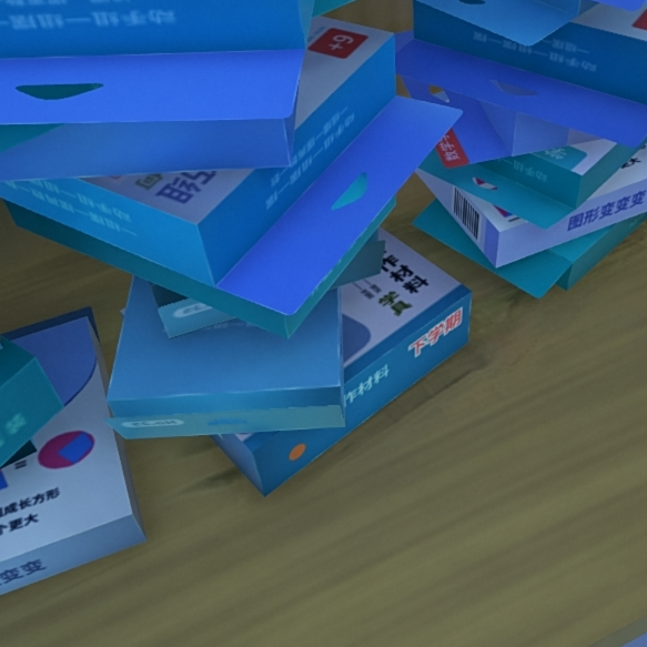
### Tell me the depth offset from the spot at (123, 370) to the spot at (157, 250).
approx. -1.8in

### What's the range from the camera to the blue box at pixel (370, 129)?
approx. 11.5in

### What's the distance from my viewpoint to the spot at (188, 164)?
approx. 9.5in

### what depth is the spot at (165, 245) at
approx. 9.6in

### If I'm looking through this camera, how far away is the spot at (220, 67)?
approx. 7.4in

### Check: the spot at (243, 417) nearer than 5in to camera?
no

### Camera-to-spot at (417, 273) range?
approx. 13.8in

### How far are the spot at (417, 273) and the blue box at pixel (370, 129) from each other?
approx. 3.1in

